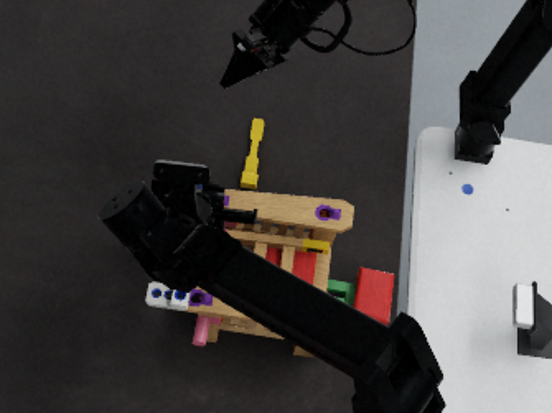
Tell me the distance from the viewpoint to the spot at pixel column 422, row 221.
1.50 meters

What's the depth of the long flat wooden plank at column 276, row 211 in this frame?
1.35 meters

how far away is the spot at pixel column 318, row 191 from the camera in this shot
1.52 meters

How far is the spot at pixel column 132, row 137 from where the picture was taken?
1.53 meters

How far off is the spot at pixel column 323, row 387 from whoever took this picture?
1.38 meters

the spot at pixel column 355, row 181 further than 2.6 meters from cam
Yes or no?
no

